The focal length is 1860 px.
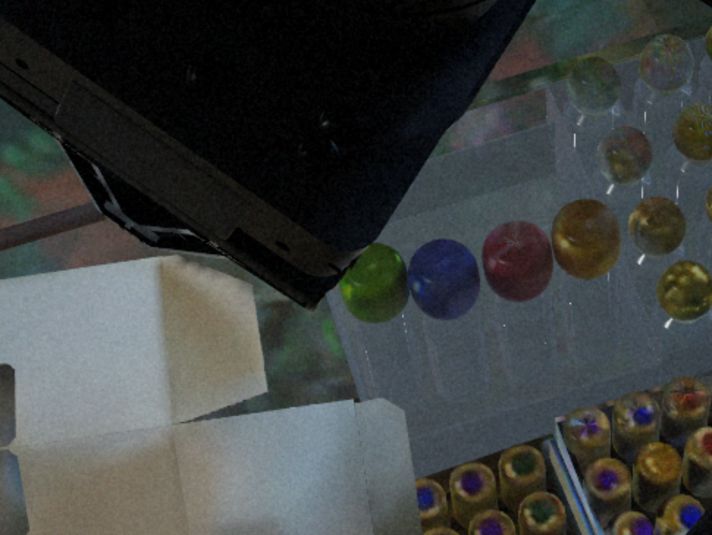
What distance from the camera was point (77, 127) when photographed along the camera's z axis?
270 mm

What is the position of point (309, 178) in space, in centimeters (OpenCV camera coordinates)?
(-0.7, -1.2, 26.1)

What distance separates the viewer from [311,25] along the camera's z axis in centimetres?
26.1

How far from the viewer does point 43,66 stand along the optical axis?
0.851 ft

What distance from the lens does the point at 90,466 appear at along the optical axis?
434 mm

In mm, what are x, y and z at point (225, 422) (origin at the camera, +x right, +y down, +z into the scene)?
(-30, 36, 432)

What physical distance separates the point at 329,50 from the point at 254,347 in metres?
0.17

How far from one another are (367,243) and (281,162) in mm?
17

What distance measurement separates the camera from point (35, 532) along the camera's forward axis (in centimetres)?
43.6

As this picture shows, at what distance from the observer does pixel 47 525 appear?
0.44 m

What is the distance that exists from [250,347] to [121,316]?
36mm

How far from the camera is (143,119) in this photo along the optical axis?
257 mm

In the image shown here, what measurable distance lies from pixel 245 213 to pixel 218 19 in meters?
0.03

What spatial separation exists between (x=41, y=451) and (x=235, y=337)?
0.172ft

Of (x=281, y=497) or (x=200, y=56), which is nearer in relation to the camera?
(x=200, y=56)

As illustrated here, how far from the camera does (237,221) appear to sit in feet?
0.88

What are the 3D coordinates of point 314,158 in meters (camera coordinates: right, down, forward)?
(-0.006, -0.015, 0.260)

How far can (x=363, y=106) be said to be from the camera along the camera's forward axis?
0.27 meters

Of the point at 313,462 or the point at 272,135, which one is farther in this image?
the point at 313,462
